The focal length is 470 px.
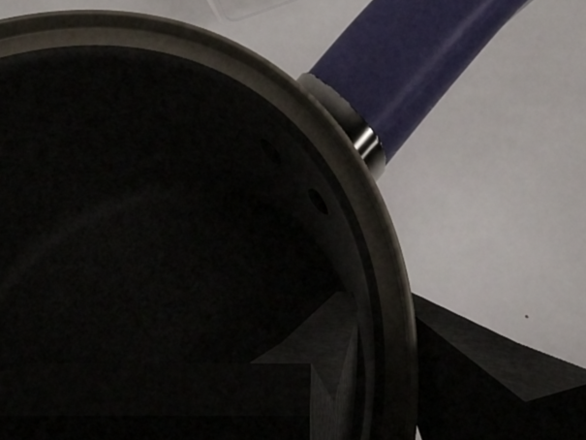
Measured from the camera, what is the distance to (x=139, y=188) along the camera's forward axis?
0.20m

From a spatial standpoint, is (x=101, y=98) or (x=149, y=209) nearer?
(x=101, y=98)

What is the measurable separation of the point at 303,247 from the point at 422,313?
96 millimetres

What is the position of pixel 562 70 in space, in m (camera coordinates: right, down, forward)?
(0.215, -0.120, 0.363)

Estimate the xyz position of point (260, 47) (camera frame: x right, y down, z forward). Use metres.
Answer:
(-0.029, -0.150, 0.411)

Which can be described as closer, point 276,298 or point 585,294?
point 276,298

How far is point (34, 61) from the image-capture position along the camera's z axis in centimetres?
13.5

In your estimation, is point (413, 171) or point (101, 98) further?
point (413, 171)

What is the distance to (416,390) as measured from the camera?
79mm

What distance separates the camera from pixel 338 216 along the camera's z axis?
11.5 cm

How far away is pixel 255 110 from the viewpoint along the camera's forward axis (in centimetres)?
12.3

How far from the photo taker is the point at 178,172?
191mm

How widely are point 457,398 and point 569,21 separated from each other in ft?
1.38

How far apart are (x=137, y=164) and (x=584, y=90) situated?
13.44 inches

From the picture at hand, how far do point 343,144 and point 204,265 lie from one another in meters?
0.10

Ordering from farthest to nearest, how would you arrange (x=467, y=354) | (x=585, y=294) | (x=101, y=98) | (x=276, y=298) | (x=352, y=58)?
1. (x=585, y=294)
2. (x=276, y=298)
3. (x=101, y=98)
4. (x=352, y=58)
5. (x=467, y=354)

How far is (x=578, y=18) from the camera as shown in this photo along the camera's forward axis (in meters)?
0.38

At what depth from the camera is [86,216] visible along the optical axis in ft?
0.66

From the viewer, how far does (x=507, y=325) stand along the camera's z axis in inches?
11.48

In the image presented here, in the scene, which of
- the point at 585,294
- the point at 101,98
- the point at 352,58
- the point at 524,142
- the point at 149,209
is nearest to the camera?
the point at 352,58

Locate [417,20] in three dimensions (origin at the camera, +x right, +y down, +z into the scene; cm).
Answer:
(3.2, -5.0, 11.6)

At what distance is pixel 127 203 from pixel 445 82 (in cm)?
14.0

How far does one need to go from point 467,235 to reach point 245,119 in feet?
0.76
